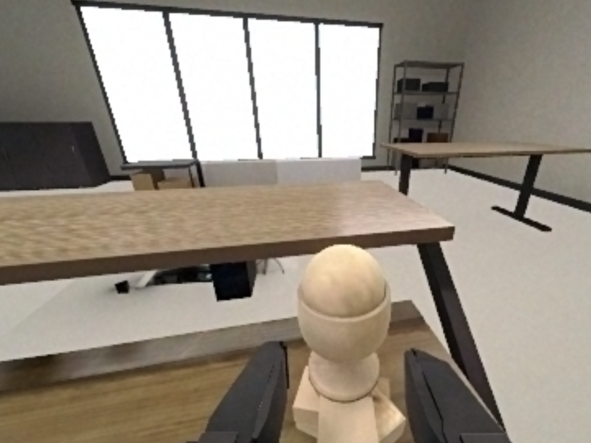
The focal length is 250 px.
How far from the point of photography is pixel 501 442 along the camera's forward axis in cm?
5.7

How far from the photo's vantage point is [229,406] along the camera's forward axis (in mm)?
81

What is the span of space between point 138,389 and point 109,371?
4.4 centimetres

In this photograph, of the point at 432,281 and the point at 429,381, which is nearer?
the point at 429,381

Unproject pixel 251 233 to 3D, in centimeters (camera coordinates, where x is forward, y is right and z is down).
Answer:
(23.0, -3.2, 1.2)

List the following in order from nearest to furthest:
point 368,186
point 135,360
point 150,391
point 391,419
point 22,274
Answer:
point 391,419 → point 22,274 → point 150,391 → point 135,360 → point 368,186

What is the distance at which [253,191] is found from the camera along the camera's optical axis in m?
0.366

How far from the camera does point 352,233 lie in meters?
0.214

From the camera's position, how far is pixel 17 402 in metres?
0.264

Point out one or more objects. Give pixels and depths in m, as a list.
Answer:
- wooden ball [343, 276]: 0.108 m
- wooden cup [355, 358]: 0.113 m

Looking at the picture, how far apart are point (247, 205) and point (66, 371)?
0.231 metres

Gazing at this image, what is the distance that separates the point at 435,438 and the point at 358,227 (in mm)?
173

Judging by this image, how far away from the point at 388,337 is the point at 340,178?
1608 mm

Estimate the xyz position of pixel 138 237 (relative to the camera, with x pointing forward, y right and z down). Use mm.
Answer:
(241, -126, 14)

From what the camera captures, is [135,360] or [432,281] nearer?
[432,281]

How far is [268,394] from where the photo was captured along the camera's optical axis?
82mm

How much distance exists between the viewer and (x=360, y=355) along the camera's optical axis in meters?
0.112

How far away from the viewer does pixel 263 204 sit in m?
0.307
